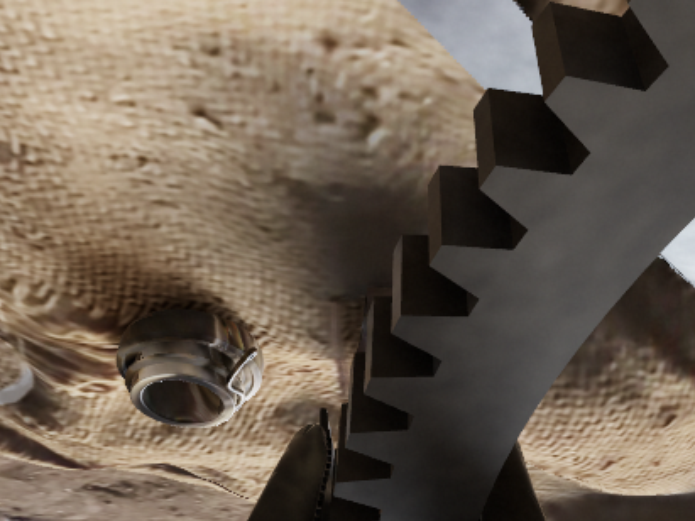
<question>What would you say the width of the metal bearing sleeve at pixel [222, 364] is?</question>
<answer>Roughly 5.5 cm.</answer>
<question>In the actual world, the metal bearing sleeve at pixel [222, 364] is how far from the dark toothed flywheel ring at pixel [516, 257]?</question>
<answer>Roughly 29.3 cm.</answer>
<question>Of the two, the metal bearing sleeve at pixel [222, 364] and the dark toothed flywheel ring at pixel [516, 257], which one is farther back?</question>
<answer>The metal bearing sleeve.</answer>
